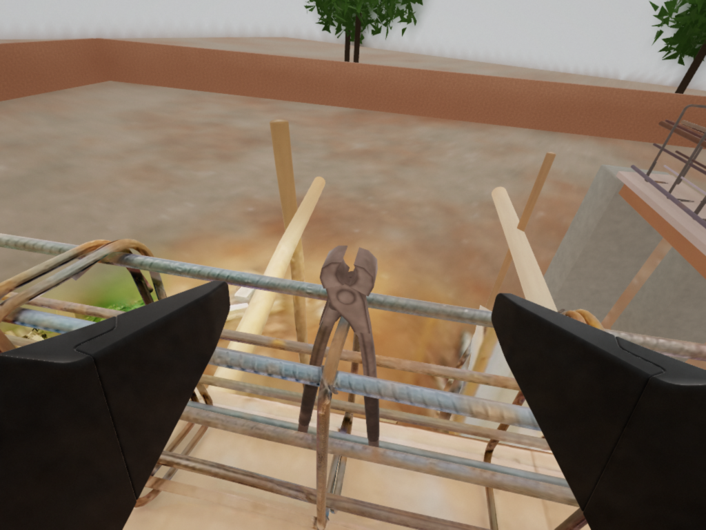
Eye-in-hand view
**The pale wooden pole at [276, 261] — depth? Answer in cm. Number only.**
104.6

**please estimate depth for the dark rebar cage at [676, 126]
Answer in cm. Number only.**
108.8

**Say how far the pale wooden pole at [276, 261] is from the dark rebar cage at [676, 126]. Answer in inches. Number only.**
53.7

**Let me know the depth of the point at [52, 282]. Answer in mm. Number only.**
234

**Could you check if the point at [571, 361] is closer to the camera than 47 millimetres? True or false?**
false

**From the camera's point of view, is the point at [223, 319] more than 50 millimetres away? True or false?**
true

